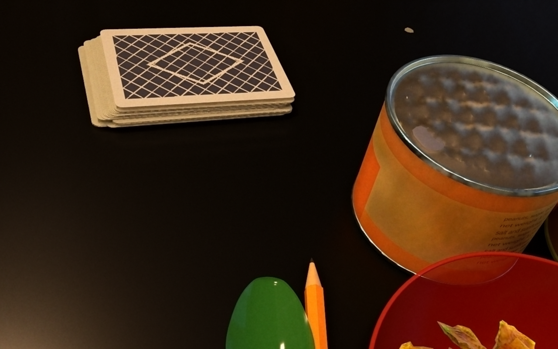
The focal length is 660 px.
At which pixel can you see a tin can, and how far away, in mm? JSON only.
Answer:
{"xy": [401, 196], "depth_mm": 265}

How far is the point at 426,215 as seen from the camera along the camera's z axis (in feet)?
0.85

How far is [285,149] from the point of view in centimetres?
32.8

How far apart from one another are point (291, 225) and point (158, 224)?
0.06m

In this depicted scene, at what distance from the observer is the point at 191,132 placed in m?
0.33

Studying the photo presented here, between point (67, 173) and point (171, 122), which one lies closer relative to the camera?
point (67, 173)

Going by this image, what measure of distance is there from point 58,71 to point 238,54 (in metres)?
0.10

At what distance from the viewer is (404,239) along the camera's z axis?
0.902 ft

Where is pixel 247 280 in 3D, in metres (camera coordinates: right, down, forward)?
(-0.013, 0.044, 0.270)

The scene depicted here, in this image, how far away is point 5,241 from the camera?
26.4 cm

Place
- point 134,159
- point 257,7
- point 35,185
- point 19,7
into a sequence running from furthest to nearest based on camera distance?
point 257,7, point 19,7, point 134,159, point 35,185

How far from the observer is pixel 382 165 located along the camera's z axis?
0.889 ft

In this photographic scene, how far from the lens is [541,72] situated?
1.369 ft

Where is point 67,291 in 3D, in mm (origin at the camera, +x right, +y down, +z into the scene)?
(-81, 45, 253)

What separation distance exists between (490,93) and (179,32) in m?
0.17

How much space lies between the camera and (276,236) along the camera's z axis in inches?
11.36

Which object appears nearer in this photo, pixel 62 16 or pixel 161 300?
pixel 161 300

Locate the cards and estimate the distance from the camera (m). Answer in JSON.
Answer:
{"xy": [195, 51], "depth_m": 0.356}

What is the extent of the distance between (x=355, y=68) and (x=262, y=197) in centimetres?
12.3
